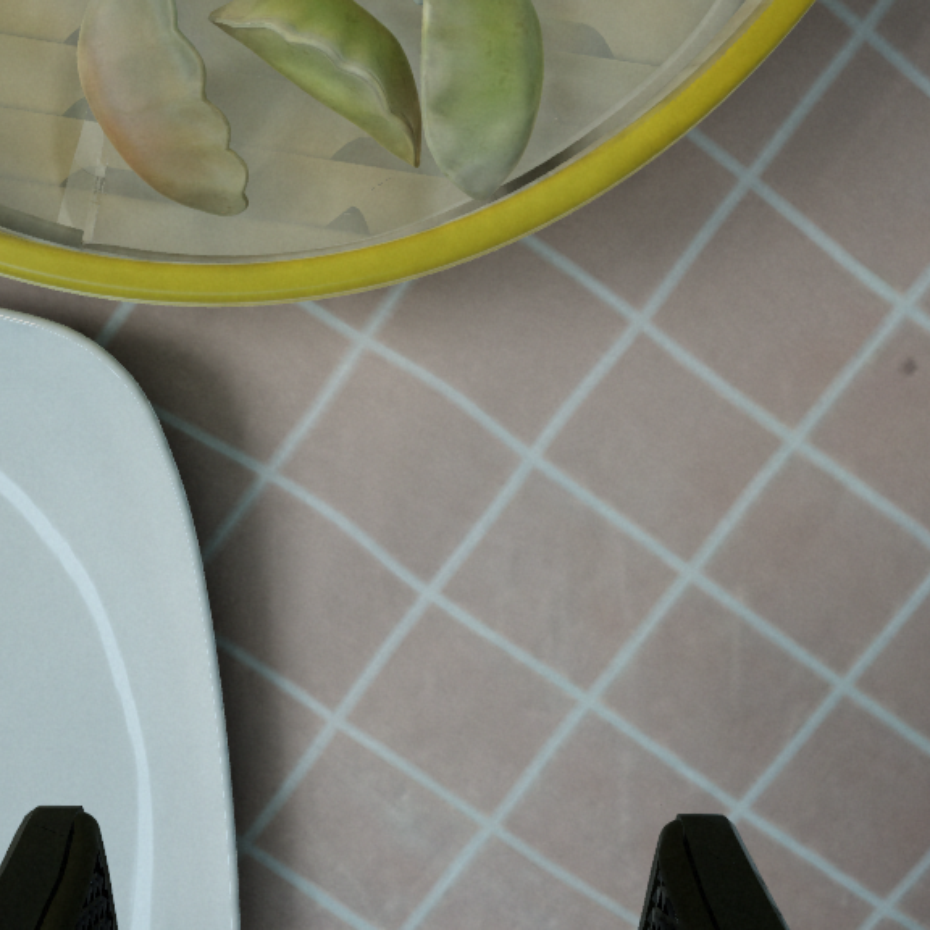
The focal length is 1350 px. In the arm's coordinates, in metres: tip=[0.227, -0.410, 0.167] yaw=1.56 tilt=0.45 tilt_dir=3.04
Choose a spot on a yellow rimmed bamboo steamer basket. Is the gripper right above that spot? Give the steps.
Yellow rimmed bamboo steamer basket: at (575, 189)
Where the gripper would land: (335, 448)
Gap right in the image ≈ 0.040 m
Gap up in the image ≈ 0.058 m
Image right, in the arm's axes = (cos(yaw), sin(yaw)) = (cos(1.56), sin(1.56)) = (0.011, 1.000)
Image up, in the arm's axes = (-sin(yaw), cos(yaw)) = (-1.000, 0.011)
Move = gap right * image right + gap up * image up = 0.040 * (0.011, 1.000) + 0.058 * (-1.000, 0.011) = (-0.058, 0.041) m
Goal = tip + move = (0.227, -0.410) + (-0.058, 0.041) = (0.169, -0.369) m
Distance to move = sqrt((-0.058)^2 + 0.041^2) = 0.071 m
Lined up (within 0.02 m)? 0.071 >= 0.02, so no
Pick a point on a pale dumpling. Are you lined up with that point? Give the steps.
Pale dumpling: at (117, 68)
Where the gripper would land: (335, 448)
Gap right in the image ≈ -0.038 m
Gap up in the image ≈ 0.080 m
Image right, in the arm's axes = (cos(yaw), sin(yaw)) = (cos(1.56), sin(1.56)) = (0.011, 1.000)
Image up, in the arm's axes = (-sin(yaw), cos(yaw)) = (-1.000, 0.011)
Move = gap right * image right + gap up * image up = -0.038 * (0.011, 1.000) + 0.080 * (-1.000, 0.011) = (-0.080, -0.037) m
Goal = tip + move = (0.227, -0.410) + (-0.080, -0.037) = (0.147, -0.447) m
Distance to move = sqrt((-0.080)^2 + (-0.037)^2) = 0.088 m
Lined up (within 0.02 m)? 0.088 >= 0.02, so no
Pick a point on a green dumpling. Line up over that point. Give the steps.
Green dumpling: at (314, 31)
Where the gripper would land: (335, 448)
Gap right in the image ≈ -0.004 m
Gap up in the image ≈ 0.086 m
Image right, in the arm's axes = (cos(yaw), sin(yaw)) = (cos(1.56), sin(1.56)) = (0.011, 1.000)
Image up, in the arm's axes = (-sin(yaw), cos(yaw)) = (-1.000, 0.011)
Move = gap right * image right + gap up * image up = -0.004 * (0.011, 1.000) + 0.086 * (-1.000, 0.011) = (-0.086, -0.003) m
Goal = tip + move = (0.227, -0.410) + (-0.086, -0.003) = (0.141, -0.413) m
Distance to move = sqrt((-0.086)^2 + (-0.003)^2) = 0.086 m
Lined up to begin with (within 0.02 m)? 0.086 >= 0.02, so no
